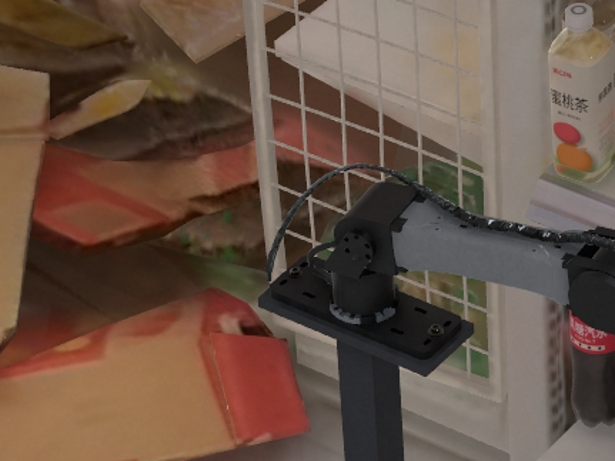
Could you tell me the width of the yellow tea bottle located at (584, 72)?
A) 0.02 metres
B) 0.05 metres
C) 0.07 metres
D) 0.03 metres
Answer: C
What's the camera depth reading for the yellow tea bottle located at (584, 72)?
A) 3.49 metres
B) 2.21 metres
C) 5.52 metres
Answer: A
